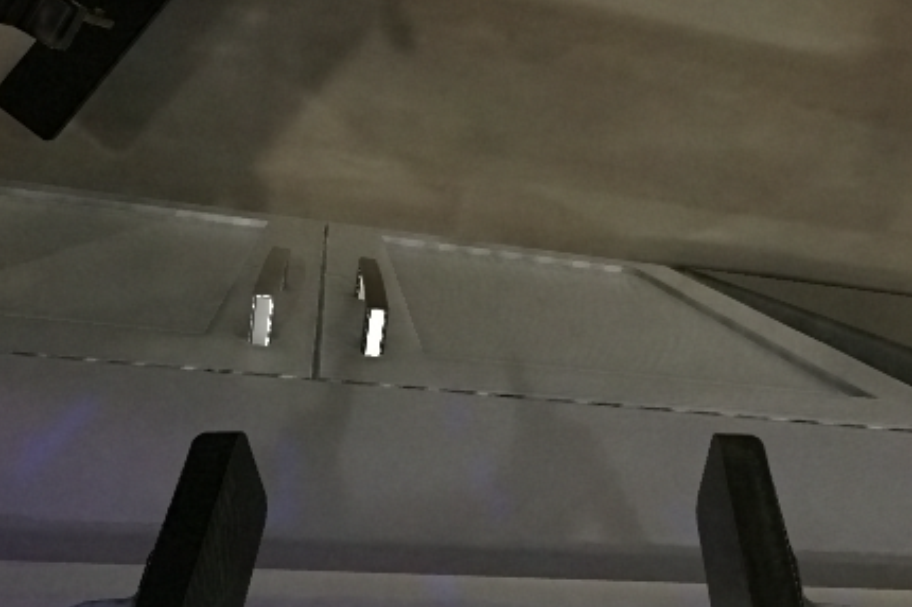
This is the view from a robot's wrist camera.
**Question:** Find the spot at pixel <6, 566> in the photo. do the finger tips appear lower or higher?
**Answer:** higher

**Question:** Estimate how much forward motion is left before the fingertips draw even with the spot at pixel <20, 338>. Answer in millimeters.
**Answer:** 198 millimeters

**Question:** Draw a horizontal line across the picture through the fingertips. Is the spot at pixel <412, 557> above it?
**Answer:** no

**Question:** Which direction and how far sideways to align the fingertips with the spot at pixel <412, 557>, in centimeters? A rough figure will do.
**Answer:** left 3 centimeters

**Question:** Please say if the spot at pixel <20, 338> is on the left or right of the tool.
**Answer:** left

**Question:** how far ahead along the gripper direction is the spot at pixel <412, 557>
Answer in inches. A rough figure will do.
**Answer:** 2 inches

